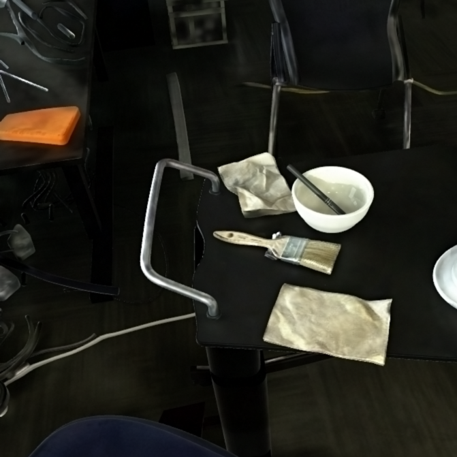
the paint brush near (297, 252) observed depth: 0.853 m
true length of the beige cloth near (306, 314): 0.168 m
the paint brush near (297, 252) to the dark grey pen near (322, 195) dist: 0.113 m
